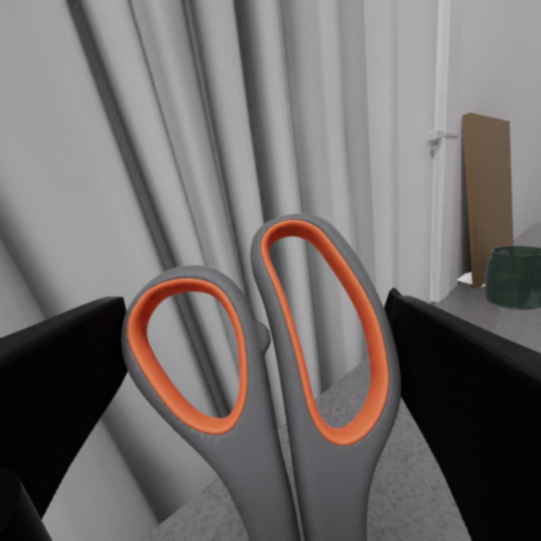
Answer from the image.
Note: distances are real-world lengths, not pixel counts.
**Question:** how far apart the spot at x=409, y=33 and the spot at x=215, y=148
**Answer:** 43.1 cm

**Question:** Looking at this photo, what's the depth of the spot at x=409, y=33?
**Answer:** 47.9 cm

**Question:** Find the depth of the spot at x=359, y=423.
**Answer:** 7.2 cm

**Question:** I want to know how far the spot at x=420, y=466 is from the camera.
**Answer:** 30.2 cm

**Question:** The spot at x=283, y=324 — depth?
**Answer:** 7.8 cm

